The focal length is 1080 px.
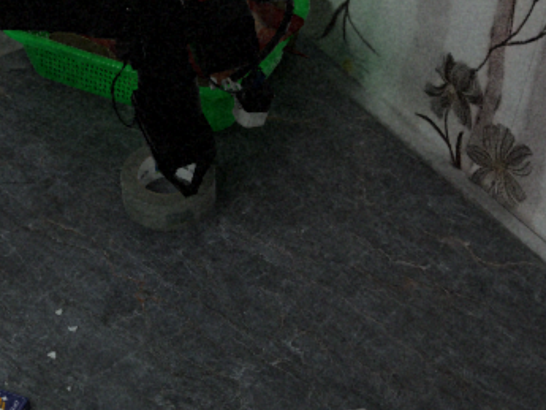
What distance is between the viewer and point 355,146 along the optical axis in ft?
4.63

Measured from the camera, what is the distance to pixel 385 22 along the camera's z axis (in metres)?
1.44

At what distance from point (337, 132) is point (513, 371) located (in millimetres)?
412

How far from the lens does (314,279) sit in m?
1.25

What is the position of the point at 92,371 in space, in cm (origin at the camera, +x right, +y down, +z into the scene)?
(-19.6, 18.0, 115.5)

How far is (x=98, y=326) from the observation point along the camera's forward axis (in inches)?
47.14

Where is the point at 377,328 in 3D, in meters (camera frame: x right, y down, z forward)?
(0.115, 0.137, 1.206)

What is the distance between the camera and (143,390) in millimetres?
1139

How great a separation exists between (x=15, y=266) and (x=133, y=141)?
251mm

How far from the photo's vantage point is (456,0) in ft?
4.32

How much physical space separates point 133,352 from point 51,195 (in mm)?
272

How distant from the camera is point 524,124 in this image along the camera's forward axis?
1.30 m

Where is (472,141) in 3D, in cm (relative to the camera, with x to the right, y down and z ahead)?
(24.7, -7.8, 138.4)

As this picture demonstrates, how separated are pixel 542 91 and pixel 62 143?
1.960 feet

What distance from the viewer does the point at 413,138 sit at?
1.45 meters

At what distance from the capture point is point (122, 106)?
1461 millimetres
